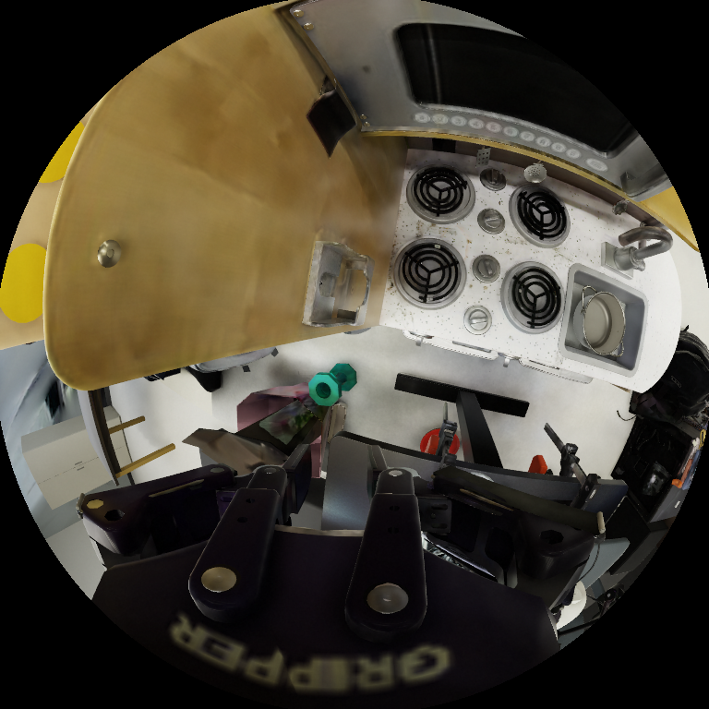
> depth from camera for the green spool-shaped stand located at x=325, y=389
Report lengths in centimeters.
About 99.5 centimeters.
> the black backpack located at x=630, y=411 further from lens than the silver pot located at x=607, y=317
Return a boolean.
True
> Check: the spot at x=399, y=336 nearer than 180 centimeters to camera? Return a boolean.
True
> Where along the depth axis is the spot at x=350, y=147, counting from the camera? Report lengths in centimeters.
About 18.4 centimeters.
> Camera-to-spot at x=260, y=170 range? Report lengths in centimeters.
About 10.5 centimeters.
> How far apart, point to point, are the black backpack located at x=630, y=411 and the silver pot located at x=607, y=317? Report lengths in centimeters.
About 93.5 centimeters.
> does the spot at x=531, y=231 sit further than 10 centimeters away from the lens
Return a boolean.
True
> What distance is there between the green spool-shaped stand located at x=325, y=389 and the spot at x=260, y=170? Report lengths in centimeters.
About 92.4 centimeters.
